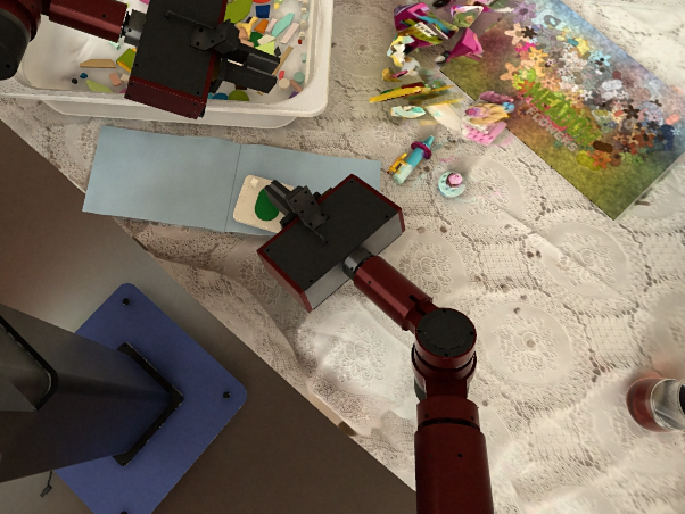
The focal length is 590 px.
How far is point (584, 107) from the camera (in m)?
0.81
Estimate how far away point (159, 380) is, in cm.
137.8
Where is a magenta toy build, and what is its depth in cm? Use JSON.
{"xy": [401, 48], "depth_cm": 80.0}
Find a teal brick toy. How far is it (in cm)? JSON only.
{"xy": [418, 154], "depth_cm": 77.9}
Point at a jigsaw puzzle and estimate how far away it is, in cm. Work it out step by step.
Position in the image: (633, 117)
Opposite edges: (493, 25), (663, 171)
Apparent size = sqrt((663 - 493)**2 + (171 - 25)**2) = 224 px
Actual size ~ 30.3 cm
Distance = focal length * actual size / apparent size = 590 * 30.3 / 224 = 79.8 cm
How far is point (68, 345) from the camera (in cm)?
87.2
